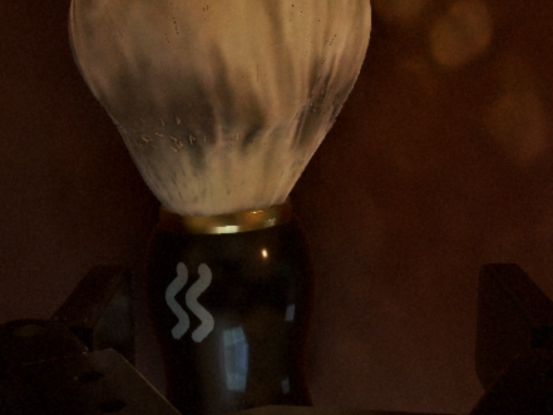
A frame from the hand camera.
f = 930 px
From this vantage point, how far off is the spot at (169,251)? 6.9 inches
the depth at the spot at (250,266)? 6.8 inches
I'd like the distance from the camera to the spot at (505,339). 6.0 inches
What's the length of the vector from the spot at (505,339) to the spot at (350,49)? 2.3 inches
